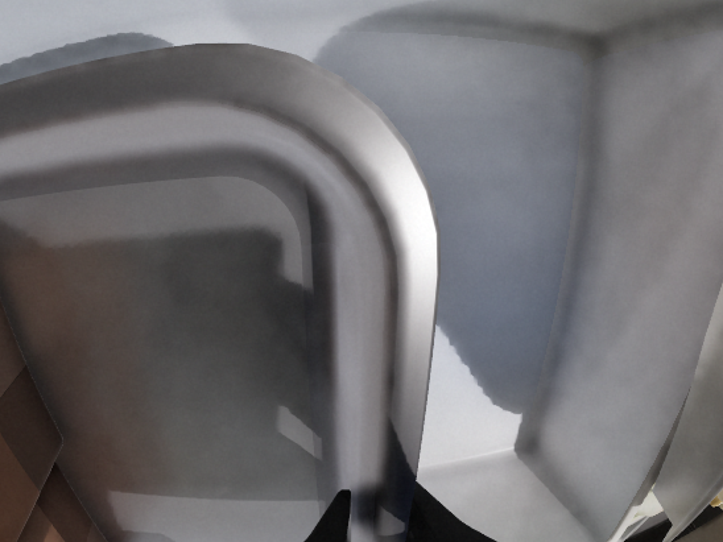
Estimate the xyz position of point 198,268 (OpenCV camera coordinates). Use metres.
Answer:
(-0.034, -0.001, 0.085)

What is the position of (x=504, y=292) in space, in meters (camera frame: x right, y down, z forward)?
(0.059, 0.009, 0.174)

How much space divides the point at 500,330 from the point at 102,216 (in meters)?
0.158

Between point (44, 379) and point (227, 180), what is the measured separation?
0.248 ft

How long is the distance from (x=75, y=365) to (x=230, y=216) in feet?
0.191

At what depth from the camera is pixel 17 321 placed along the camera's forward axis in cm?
8.5

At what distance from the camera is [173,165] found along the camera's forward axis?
0.077 metres

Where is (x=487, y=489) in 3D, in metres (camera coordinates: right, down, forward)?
(0.066, 0.113, 0.199)

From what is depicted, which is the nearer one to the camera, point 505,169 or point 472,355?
point 505,169

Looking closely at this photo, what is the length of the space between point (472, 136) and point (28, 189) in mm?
136

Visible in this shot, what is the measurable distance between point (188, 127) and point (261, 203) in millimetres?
22

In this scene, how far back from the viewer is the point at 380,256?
0.225 ft

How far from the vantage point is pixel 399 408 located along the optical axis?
78 mm

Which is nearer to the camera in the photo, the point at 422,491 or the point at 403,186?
the point at 403,186

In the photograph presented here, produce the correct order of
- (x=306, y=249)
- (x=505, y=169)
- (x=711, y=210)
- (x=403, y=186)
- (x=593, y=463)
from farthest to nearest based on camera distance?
1. (x=593, y=463)
2. (x=505, y=169)
3. (x=711, y=210)
4. (x=306, y=249)
5. (x=403, y=186)

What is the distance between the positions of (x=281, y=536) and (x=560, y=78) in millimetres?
190

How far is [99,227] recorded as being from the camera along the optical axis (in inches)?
3.12

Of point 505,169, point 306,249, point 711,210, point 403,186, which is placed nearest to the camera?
point 403,186

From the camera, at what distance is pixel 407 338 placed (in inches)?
2.84

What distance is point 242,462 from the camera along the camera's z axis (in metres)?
0.107

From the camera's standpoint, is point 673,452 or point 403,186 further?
point 673,452

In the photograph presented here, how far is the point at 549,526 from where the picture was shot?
180 mm

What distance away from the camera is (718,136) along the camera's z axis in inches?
4.09
